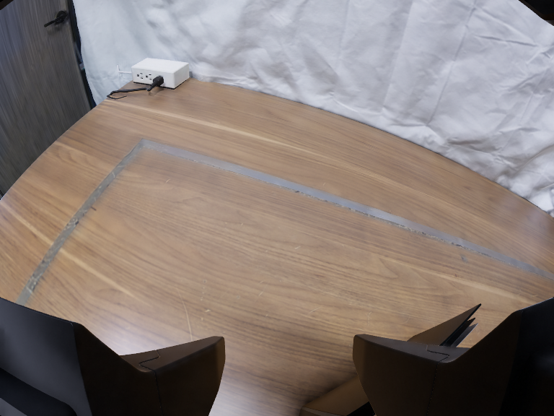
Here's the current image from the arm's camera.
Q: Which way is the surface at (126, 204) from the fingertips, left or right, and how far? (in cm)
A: Left: 23.0cm.
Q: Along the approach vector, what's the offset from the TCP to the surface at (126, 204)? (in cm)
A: Roughly 26.0cm.
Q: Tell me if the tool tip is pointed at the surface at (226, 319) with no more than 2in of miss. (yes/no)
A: No.
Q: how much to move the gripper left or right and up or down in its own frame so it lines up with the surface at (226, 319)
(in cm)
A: Left: 6.2cm, down: 5.0cm.
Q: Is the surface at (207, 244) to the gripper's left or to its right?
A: Left.
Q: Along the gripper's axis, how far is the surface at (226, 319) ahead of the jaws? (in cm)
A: Roughly 20.3cm.
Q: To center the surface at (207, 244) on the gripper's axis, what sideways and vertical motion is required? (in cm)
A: Left: 9.6cm, up: 3.6cm.
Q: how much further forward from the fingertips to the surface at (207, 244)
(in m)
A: Roughly 0.249m.
